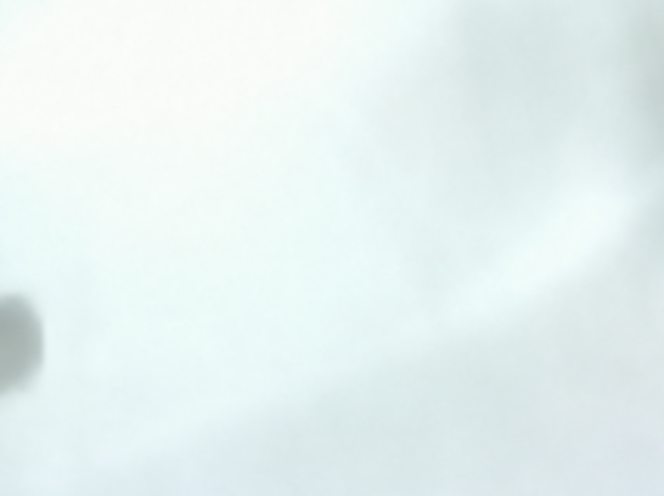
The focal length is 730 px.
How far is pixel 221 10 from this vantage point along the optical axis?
4.91 inches

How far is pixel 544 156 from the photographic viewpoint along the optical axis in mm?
117

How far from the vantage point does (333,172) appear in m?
0.12

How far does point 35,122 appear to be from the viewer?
0.12 metres

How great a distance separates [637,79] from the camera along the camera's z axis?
0.388ft

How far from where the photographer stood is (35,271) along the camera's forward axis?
111mm

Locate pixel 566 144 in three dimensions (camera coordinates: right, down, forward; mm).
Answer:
(39, -17, 117)

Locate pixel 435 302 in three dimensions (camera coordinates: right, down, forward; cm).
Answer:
(1.6, 0.8, 11.1)

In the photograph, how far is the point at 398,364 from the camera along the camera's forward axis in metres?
0.11

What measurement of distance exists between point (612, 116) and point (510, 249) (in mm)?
30

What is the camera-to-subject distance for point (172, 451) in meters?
0.10

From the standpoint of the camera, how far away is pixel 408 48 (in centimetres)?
11.9

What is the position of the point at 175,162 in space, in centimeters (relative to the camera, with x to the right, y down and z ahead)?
(-2.5, -1.4, 11.6)

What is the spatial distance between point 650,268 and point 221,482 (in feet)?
0.24
